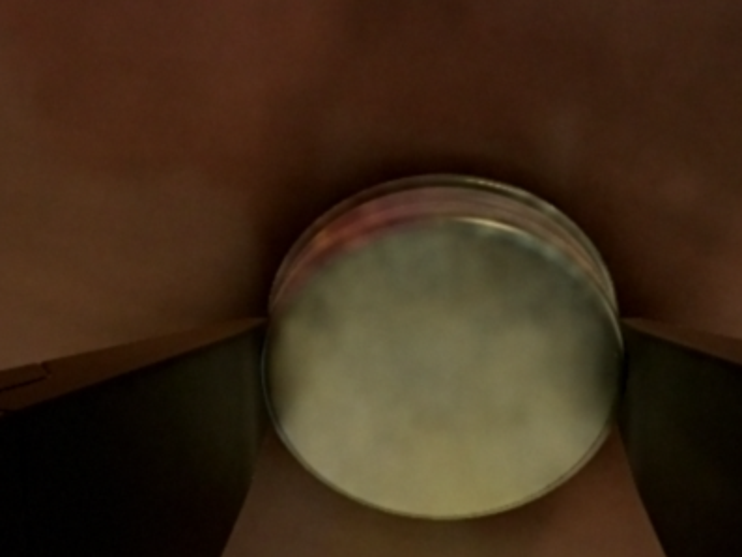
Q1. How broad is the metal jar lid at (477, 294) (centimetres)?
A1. approximately 4.1 centimetres

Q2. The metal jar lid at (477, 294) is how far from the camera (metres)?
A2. approximately 0.084 metres

